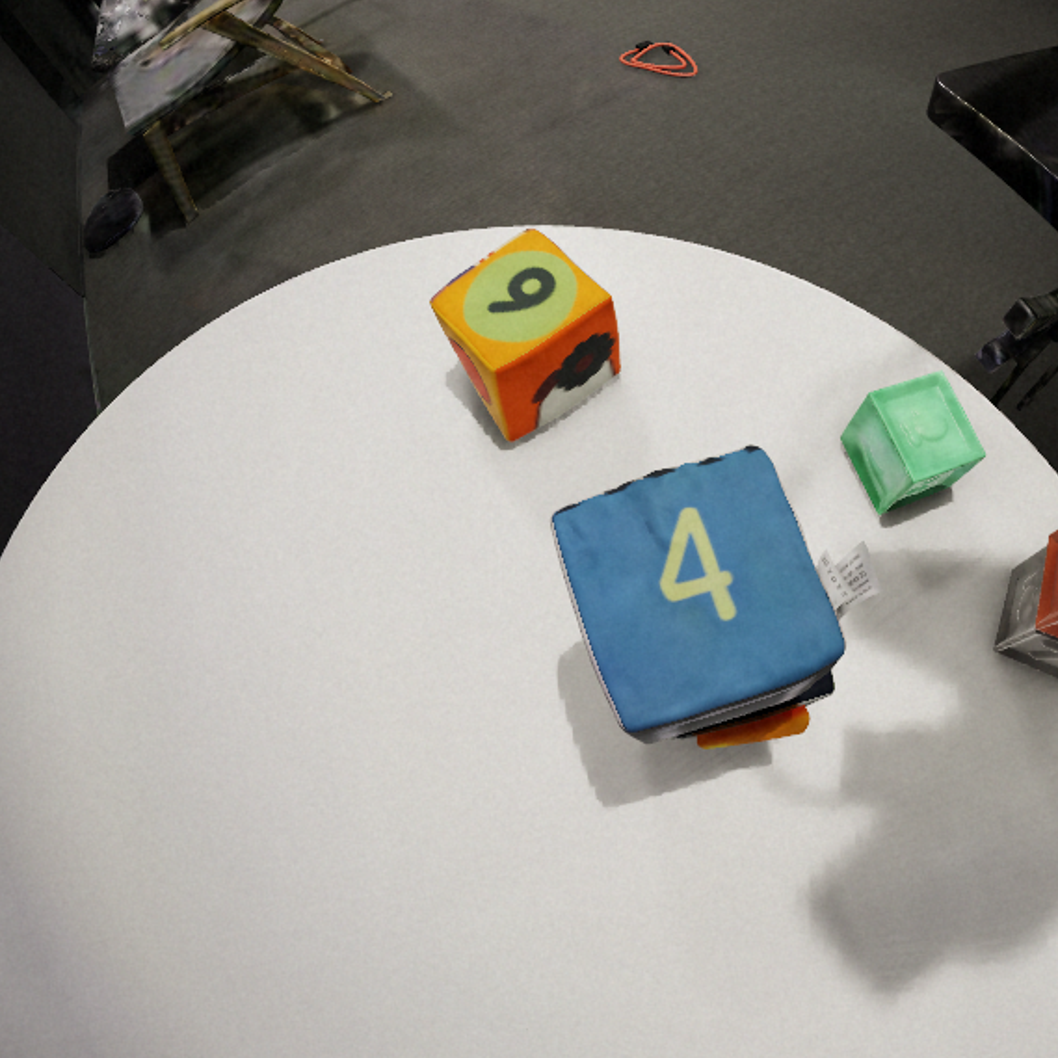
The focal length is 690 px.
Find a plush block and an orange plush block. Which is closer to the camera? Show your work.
Plush block: at (681, 569), depth ≈ 21.5 cm
Orange plush block: at (534, 361), depth ≈ 34.7 cm
Comparison: 21.5 < 34.7
Closer: plush block
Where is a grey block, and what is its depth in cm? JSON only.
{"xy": [1014, 631], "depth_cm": 32.8}
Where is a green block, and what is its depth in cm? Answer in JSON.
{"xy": [912, 460], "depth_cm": 32.7}
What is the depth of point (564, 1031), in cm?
32.0
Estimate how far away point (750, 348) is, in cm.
41.2
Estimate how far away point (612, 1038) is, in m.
0.316
